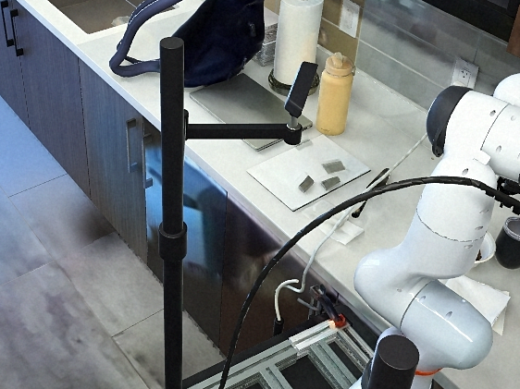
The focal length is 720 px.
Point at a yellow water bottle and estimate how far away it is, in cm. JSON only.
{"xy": [333, 112], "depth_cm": 214.1}
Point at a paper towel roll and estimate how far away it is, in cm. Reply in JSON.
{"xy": [292, 23], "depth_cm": 221.1}
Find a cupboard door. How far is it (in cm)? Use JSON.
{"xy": [57, 123], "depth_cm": 305.5}
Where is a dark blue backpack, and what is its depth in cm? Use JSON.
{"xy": [241, 27], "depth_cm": 232.6}
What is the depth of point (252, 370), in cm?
150.7
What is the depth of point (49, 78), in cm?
295.7
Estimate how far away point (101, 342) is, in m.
2.56
